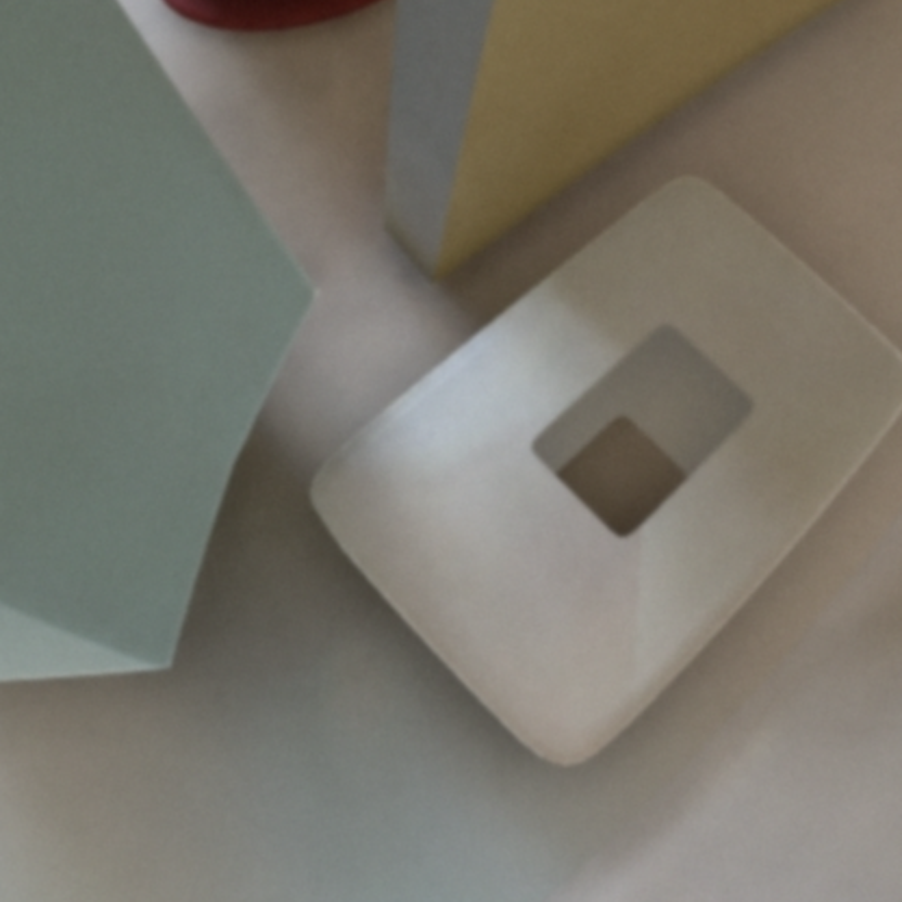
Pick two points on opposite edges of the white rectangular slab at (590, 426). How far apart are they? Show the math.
Real size ~ 5.2 cm
Opposite edges: (489, 325), (754, 590)
Apparent size = sqrt((754 - 489)**2 + (590 - 325)**2) = 375 px
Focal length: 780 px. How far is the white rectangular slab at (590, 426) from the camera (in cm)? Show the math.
Distance from the camera = focal length * real size / apparent size = 780 * 5.2 / 375 = 10.8 cm
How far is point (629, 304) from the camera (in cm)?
11.4
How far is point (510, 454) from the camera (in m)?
0.10
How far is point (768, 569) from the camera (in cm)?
10.1
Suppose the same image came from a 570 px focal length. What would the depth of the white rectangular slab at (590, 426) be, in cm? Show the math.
Distance from the camera = focal length * real size / apparent size = 570 * 5.2 / 375 = 7.9 cm
